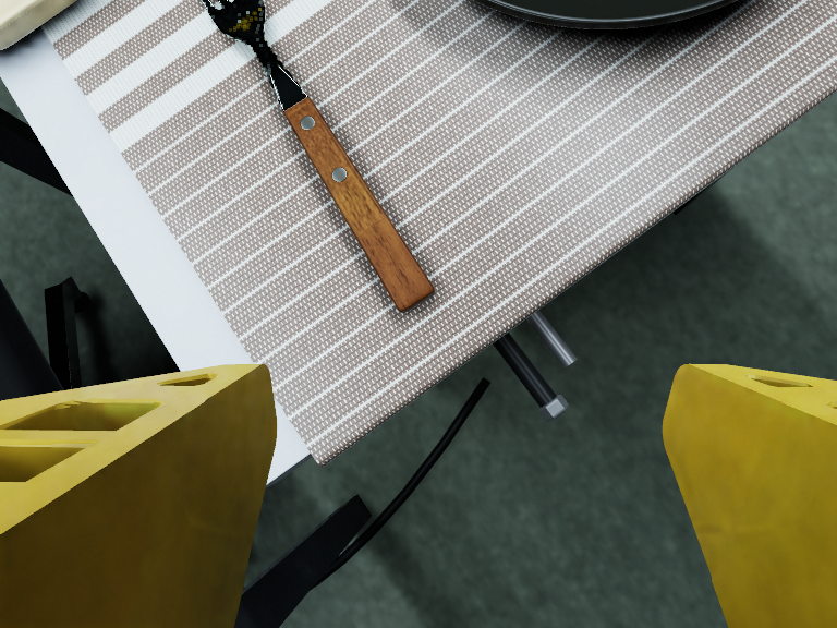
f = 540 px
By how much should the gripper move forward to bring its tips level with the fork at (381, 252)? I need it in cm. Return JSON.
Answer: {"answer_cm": 13.0}
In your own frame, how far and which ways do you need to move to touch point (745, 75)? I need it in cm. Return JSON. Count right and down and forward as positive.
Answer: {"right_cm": 12.3, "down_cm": -2.9, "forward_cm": 17.0}
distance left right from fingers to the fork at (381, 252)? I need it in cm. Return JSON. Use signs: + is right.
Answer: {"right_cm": -2.2}
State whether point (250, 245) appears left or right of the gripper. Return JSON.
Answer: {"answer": "left"}
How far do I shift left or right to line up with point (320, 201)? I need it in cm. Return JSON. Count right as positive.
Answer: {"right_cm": -4.8}
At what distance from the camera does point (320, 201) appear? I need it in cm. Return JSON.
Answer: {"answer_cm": 22.8}
